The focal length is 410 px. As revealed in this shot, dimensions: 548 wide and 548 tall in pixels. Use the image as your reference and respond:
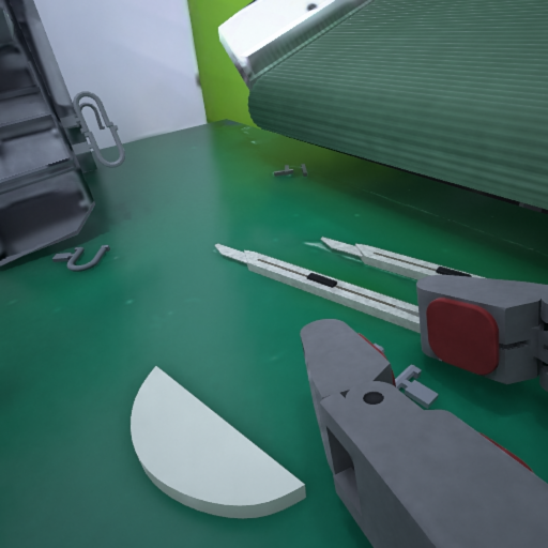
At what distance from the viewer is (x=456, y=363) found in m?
0.178

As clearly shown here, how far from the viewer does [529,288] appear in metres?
0.165

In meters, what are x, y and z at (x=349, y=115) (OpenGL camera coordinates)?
(0.062, 0.130, -0.338)

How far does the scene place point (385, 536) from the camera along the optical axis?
102 millimetres

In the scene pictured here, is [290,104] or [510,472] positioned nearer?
[510,472]

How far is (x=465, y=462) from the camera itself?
9.2 cm

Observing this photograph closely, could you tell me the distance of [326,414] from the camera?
11.9 centimetres

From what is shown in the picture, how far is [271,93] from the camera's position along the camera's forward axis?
416 millimetres

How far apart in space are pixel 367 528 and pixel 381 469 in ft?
0.106

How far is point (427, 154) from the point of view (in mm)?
289

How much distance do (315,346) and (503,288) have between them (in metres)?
0.083

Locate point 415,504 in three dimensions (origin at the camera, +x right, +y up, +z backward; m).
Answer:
(0.029, -0.047, -0.085)

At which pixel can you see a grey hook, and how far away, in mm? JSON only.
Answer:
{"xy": [428, 399], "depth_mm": 183}

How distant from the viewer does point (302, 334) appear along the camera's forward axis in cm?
16.5

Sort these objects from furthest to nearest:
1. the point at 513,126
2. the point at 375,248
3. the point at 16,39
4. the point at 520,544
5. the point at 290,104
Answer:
the point at 290,104 → the point at 16,39 → the point at 375,248 → the point at 513,126 → the point at 520,544

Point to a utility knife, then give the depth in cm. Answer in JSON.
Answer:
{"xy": [311, 283], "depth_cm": 26.1}

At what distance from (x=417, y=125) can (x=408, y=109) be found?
1.6 centimetres

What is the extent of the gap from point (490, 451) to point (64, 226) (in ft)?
1.101

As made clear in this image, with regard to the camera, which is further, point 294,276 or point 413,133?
point 413,133
